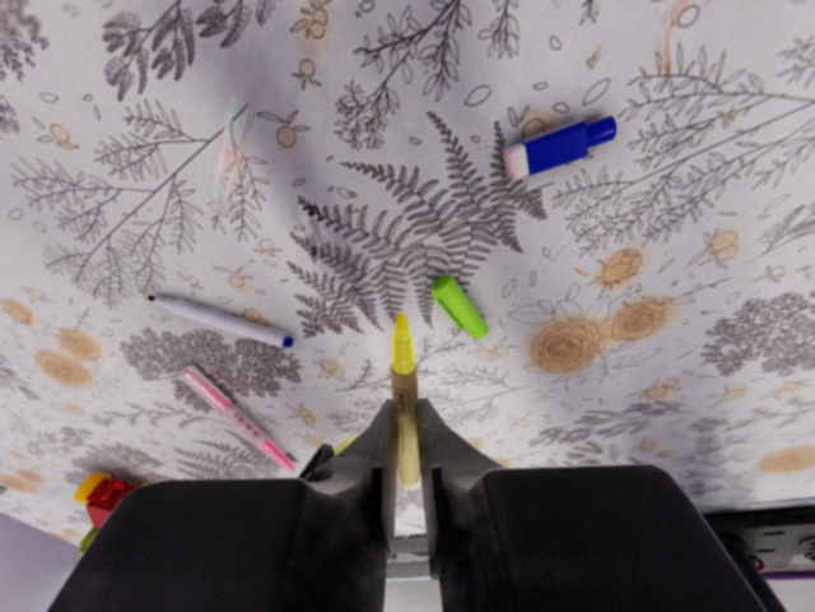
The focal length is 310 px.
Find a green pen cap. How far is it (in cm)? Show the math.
Position in the image: (467, 320)
Edge pixels: (437, 279), (480, 339)
Size in pixels = √((480 − 437)² + (339 − 279)²) = 74 px
Real size ≈ 4.3 cm
Depth = focal length × real size / size in pixels = 310 × 4.3 / 74 = 18.0 cm
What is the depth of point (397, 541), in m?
0.373
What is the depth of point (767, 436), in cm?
22.1
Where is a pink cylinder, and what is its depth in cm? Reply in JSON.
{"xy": [209, 394], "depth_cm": 22.5}
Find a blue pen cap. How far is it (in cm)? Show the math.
Position in the image: (538, 154)
Edge pixels: (554, 127), (566, 162)
Size in pixels = √((566 − 554)² + (162 − 127)²) = 37 px
Real size ≈ 1.5 cm
Depth = focal length × real size / size in pixels = 310 × 1.5 / 37 = 12.6 cm
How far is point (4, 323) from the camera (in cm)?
21.3
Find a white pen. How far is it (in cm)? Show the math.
Position in the image: (248, 332)
Edge pixels: (147, 297), (292, 343)
Size in pixels = √((292 − 147)² + (343 − 297)²) = 152 px
Real size ≈ 8.9 cm
Depth = focal length × real size / size in pixels = 310 × 8.9 / 152 = 18.2 cm
